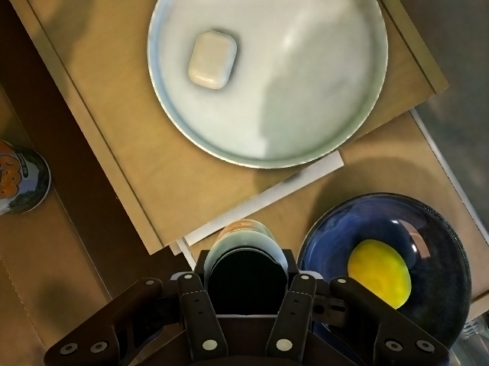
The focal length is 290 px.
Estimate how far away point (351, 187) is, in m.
0.370
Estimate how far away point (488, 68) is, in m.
0.392
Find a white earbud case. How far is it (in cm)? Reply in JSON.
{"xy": [208, 72], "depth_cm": 30.6}
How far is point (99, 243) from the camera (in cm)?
39.6
